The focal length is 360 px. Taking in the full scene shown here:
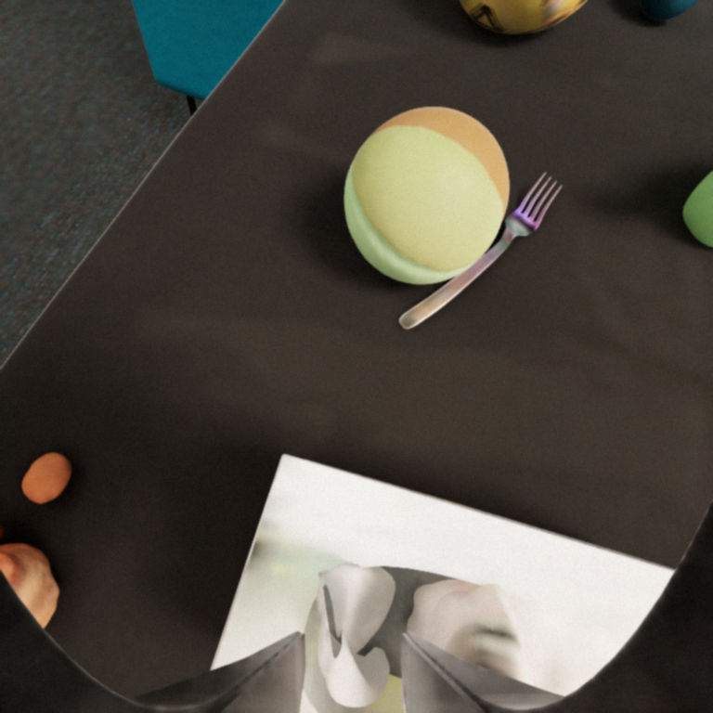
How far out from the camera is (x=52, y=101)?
3.436 feet

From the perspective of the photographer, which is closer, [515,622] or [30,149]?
[515,622]

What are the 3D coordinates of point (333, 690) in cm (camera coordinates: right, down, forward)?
(-0.8, 11.0, 11.9)

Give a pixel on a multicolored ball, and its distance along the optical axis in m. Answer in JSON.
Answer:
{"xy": [452, 201], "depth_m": 0.199}

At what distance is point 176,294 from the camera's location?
0.909 feet

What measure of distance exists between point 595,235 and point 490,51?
0.230 m

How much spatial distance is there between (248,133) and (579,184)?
0.996ft

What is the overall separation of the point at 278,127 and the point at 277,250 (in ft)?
0.425

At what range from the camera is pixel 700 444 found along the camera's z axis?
0.259 meters

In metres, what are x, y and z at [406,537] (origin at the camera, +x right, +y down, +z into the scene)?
(0.020, 0.073, 0.144)

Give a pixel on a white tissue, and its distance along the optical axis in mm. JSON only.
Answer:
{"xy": [365, 609], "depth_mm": 145}

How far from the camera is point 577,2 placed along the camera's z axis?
33.0 centimetres

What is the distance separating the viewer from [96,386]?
0.833 feet

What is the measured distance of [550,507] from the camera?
0.242 meters

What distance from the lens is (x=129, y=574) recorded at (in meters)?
0.221

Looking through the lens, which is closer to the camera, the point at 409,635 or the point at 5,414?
the point at 409,635

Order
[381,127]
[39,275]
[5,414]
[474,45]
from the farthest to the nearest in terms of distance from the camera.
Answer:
[39,275], [474,45], [5,414], [381,127]

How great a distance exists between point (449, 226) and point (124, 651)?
310 millimetres

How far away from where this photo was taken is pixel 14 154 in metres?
0.987
